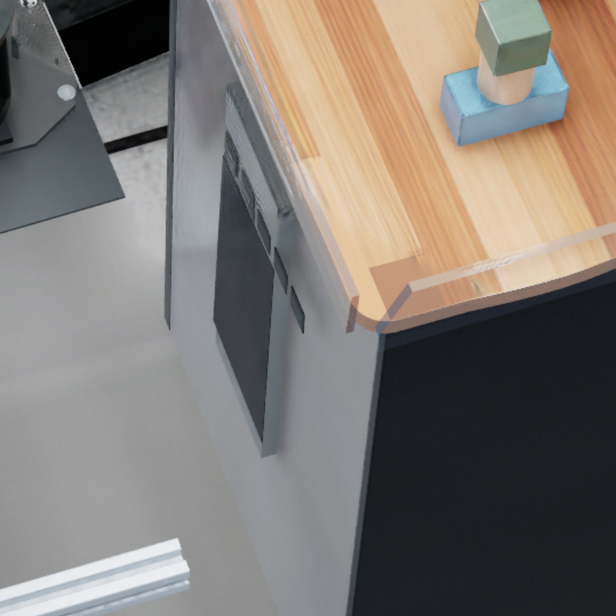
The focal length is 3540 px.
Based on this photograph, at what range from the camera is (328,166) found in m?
1.856

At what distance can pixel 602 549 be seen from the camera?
7.015 ft

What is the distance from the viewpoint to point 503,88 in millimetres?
1833

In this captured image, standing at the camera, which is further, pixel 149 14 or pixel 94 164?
pixel 149 14

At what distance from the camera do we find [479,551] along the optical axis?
6.826 feet

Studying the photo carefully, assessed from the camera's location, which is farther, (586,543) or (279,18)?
(586,543)

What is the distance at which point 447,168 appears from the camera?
6.097ft

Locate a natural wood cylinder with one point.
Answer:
[512,87]

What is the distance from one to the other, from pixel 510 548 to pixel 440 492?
11.1 centimetres

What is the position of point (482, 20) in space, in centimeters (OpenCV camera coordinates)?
(8.9, -14.7, 181.0)

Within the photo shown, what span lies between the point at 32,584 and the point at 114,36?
2.725ft

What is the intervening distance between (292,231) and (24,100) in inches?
7.58

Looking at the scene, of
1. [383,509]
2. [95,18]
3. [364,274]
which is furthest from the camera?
[95,18]

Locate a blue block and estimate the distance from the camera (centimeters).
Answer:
(460, 106), 184.4 centimeters

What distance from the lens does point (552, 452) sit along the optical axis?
2004mm

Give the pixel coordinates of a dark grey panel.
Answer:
[253, 300]

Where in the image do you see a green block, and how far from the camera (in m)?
[521, 17], 1.803 m

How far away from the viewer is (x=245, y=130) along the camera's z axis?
1964 millimetres

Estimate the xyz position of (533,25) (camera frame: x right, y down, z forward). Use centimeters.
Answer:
(11.5, -14.4, 180.1)

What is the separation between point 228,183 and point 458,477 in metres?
0.220

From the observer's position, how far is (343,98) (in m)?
1.879
